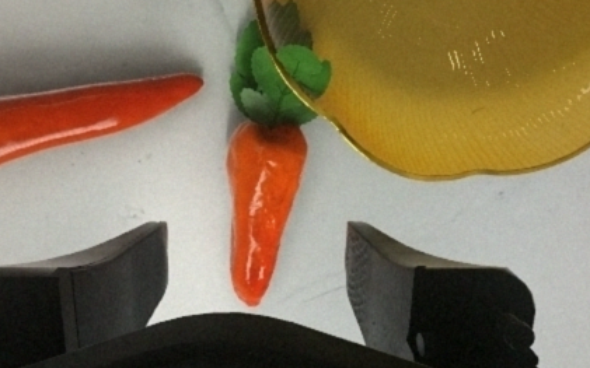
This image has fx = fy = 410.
**Depth check: which is nearer the camera, the orange carrot located at (268, 130) or point (314, 177)?**
orange carrot located at (268, 130)

**Which of point (501, 300) and point (21, 39) is at the greater distance from the camera?**
point (21, 39)

**Tell me which of point (24, 195) and point (212, 9) sits nearer to the lens.**
point (212, 9)

**If I drew a straight line from the orange carrot located at (268, 130) to point (24, 195), how long would it be? In centimeters, please. Leave out the unit.**
13.8

**What is the distance between the camera and point (194, 158)? In centimeters, please. Leave out the unit.**
22.6

**Next, the distance between point (314, 177) and point (501, 300). In centimeters, please. Leave out the unit.**
17.1

**Give an estimate of the distance between point (21, 39) and point (194, 158). In centimeters, please. Leave out the unit.**
10.0

